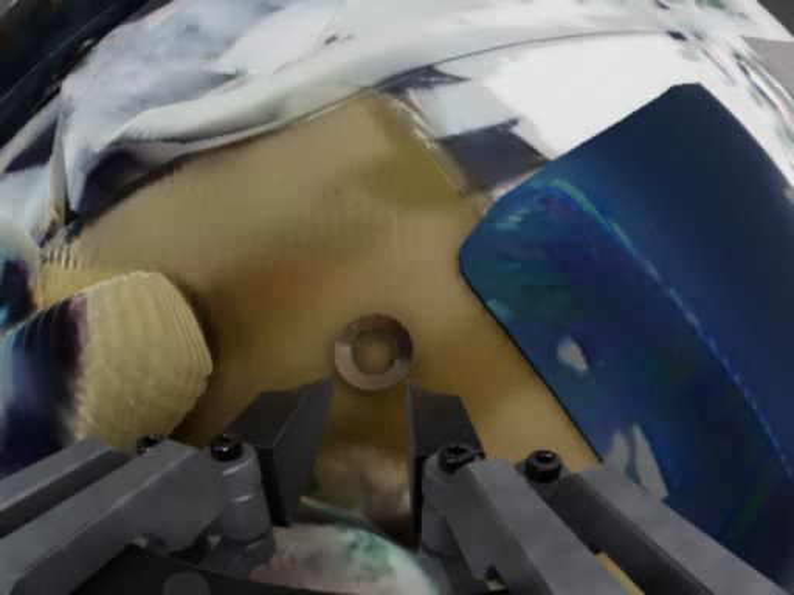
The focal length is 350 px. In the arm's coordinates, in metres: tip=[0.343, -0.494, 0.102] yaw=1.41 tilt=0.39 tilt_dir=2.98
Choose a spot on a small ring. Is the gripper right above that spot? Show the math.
Small ring: pixel (341, 344)
Spot straight below the gripper: (373, 387)
Gap right in the image: about -0.013 m
Gap up in the image: about 0.017 m
Image right, in the arm's axes = (cos(yaw), sin(yaw)) = (cos(1.41), sin(1.41)) = (0.160, 0.987)
Image up, in the arm's axes = (-sin(yaw), cos(yaw)) = (-0.987, 0.160)
Move = gap right * image right + gap up * image up = -0.013 * (0.160, 0.987) + 0.017 * (-0.987, 0.160) = (-0.019, -0.010) m
New position = tip + move = (0.343, -0.494) + (-0.019, -0.010) = (0.324, -0.504) m
Length of the move = sqrt((-0.019)^2 + (-0.010)^2) = 0.021 m
Lined up (within 0.02 m)? 0.021 >= 0.02, so no
